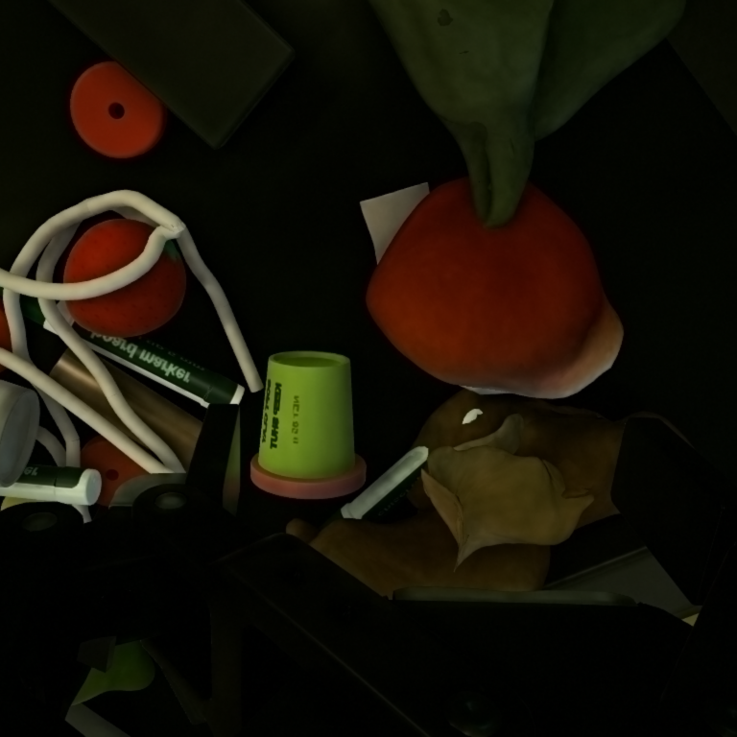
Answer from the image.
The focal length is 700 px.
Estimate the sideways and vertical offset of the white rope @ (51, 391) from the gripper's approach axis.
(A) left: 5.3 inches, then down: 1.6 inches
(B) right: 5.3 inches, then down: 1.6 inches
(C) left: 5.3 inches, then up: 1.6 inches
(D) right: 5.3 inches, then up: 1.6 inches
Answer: A
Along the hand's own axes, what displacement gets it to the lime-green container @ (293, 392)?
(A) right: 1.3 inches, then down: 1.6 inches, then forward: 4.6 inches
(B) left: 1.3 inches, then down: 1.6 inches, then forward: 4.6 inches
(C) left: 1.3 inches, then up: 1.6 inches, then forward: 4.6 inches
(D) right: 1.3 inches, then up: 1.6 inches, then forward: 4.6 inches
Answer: B
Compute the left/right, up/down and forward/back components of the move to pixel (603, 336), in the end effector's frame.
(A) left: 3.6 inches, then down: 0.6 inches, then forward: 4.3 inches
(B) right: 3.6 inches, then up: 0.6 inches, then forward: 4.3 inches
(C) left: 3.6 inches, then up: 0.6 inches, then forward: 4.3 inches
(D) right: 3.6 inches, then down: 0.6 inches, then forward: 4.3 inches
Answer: D
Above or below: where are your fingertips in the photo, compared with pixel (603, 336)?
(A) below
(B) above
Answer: A
